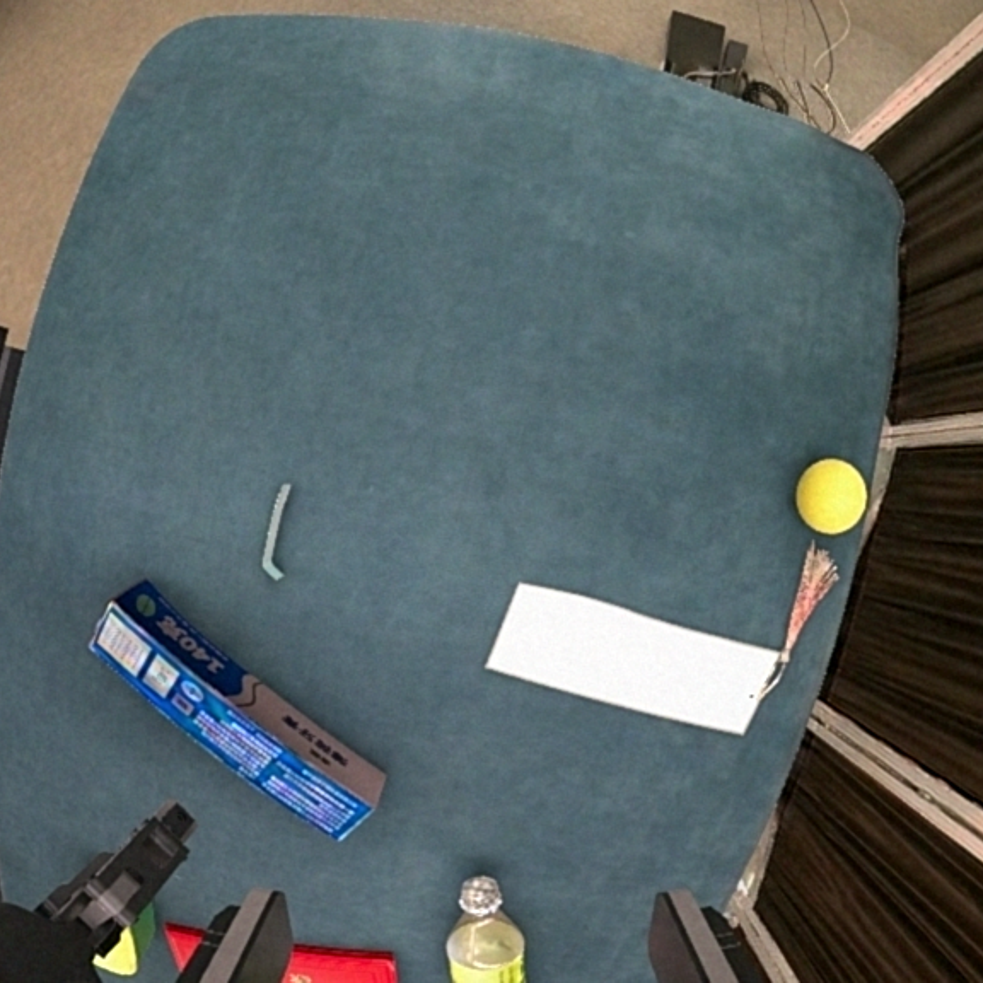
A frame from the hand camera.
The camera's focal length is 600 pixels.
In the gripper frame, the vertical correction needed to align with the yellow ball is ninety-seven millimetres up.
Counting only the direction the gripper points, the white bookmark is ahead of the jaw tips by two hundred ninety millimetres.
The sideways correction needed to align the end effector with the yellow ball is two hundred thirty-six millimetres right.
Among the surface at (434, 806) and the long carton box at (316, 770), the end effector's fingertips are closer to the long carton box at (316, 770).
